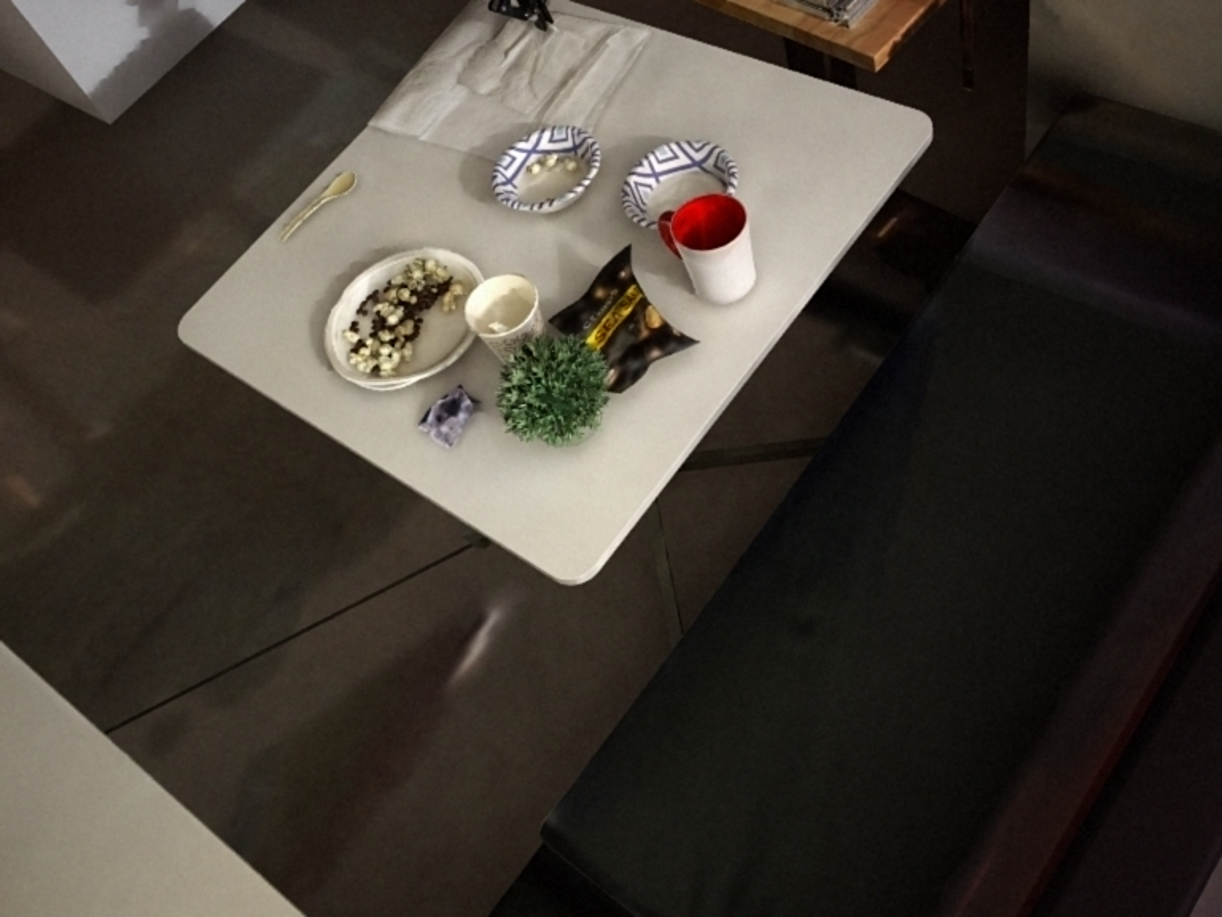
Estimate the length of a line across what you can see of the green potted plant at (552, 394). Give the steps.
True span ≈ 12.5 cm
Edges: (549, 335), (555, 447)
Span in pixels = √((555 − 549)² + (447 − 335)²) = 112 px
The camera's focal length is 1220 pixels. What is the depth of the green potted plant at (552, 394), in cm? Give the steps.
Depth = focal length × true span / span in pixels = 1220 × 12.5 / 112 = 136.2 cm
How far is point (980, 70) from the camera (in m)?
2.56
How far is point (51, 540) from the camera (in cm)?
255.2
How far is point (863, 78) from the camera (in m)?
2.64
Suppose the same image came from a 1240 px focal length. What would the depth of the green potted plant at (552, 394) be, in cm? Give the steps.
Depth = focal length × true span / span in pixels = 1240 × 12.5 / 112 = 138.4 cm
